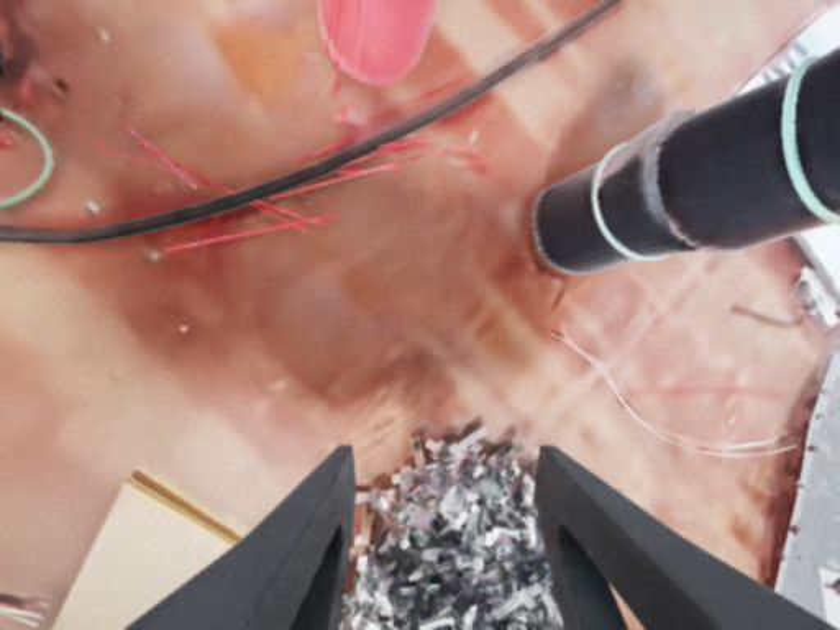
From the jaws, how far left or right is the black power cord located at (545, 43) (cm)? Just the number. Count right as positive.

4.9

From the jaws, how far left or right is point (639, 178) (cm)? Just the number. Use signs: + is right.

5.6

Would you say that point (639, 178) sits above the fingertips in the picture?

Yes.

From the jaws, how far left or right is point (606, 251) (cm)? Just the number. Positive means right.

6.1

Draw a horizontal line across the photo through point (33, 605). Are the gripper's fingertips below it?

No.

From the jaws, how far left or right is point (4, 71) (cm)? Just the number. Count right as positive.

-13.3

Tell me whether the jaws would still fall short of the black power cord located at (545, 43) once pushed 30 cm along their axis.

No.

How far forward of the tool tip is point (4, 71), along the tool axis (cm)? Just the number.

7.1

